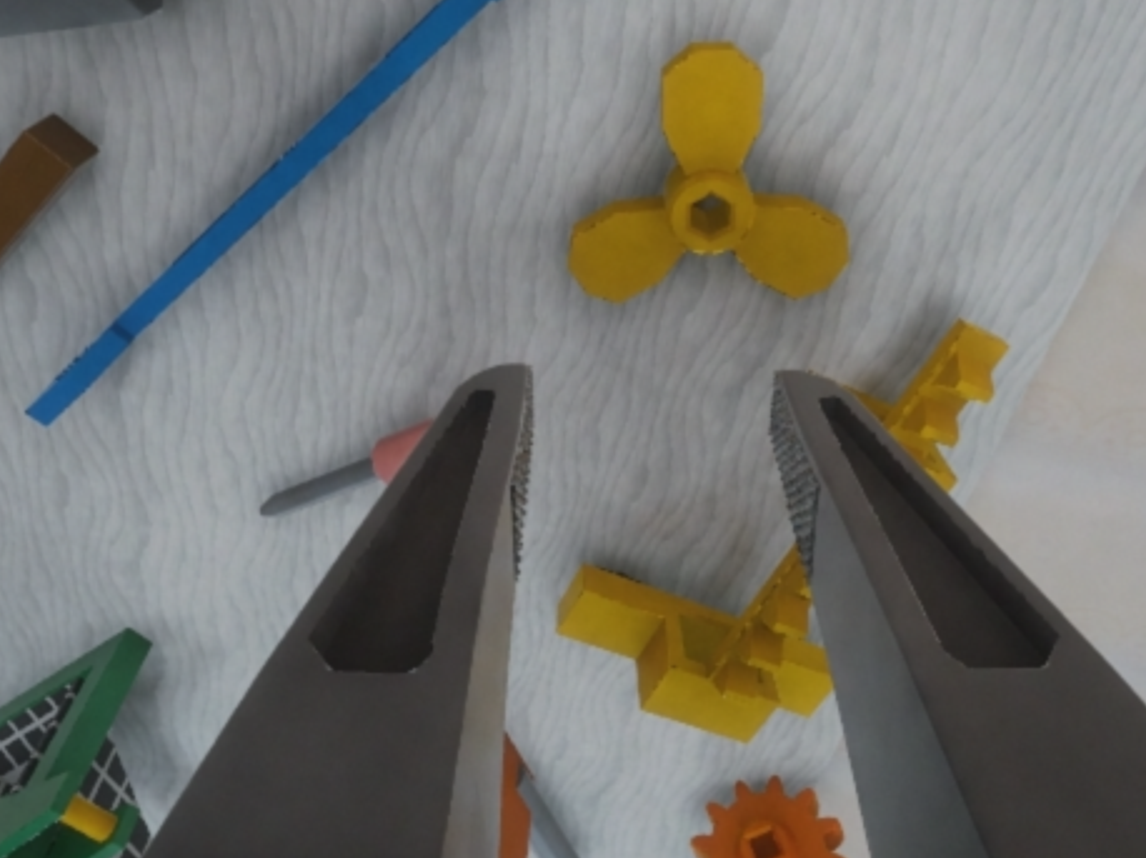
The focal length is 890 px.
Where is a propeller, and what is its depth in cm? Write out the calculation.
Position in the image: (616, 266)
Edge pixels: (705, 42), (708, 254)
Size in the image = sqrt((708 - 705)^2 + (254 - 42)^2) = 212 px
Real size ≈ 4.4 cm
Distance from the camera = focal length * real size / size in the image = 890 * 4.4 / 212 = 18.5 cm
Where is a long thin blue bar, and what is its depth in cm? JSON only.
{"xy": [268, 188], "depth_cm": 19.3}
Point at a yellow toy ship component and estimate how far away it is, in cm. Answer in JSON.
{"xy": [659, 629], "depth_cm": 24.7}
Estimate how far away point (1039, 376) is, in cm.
23.1
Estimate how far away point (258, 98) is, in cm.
19.0
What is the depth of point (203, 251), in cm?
20.1
